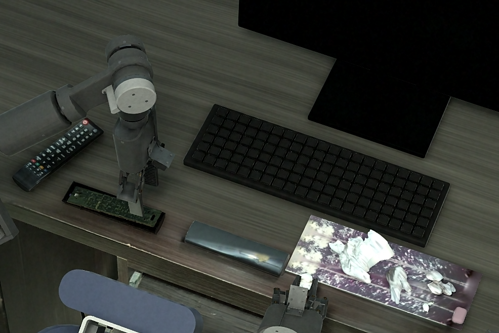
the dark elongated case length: 0.17 meters
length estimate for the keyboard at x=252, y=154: 0.44 meters
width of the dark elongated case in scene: 0.04 meters
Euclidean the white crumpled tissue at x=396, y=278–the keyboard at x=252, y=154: 0.34 meters
